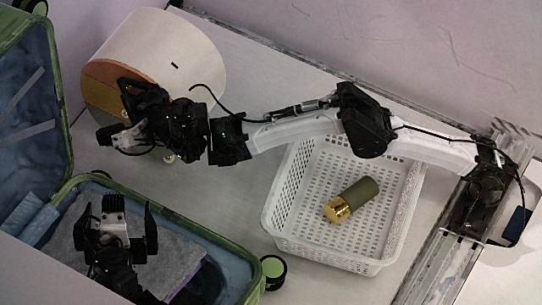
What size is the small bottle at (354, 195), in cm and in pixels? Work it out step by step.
True size: about 12.0 cm
Opposite edges: (326, 217), (375, 181)
Apparent size = sqrt((375 - 326)^2 + (217 - 181)^2) = 61 px
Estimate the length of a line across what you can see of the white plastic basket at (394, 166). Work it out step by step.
True size: about 26.6 cm
Opposite edges: (274, 179), (409, 224)
Apparent size = sqrt((409 - 274)^2 + (224 - 179)^2) = 142 px
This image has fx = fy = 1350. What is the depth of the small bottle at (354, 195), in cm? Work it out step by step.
Distance from the camera = focal length * true size / apparent size = 1350 * 12.0 / 61 = 265.6 cm
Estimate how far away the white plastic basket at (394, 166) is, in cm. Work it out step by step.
Distance from the camera = focal length * true size / apparent size = 1350 * 26.6 / 142 = 252.9 cm
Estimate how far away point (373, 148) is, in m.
2.414
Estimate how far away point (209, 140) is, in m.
2.384
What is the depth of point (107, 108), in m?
2.619
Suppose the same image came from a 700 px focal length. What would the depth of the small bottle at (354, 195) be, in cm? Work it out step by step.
Distance from the camera = focal length * true size / apparent size = 700 * 12.0 / 61 = 137.7 cm
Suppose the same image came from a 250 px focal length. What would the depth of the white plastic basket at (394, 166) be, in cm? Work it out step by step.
Distance from the camera = focal length * true size / apparent size = 250 * 26.6 / 142 = 46.8 cm
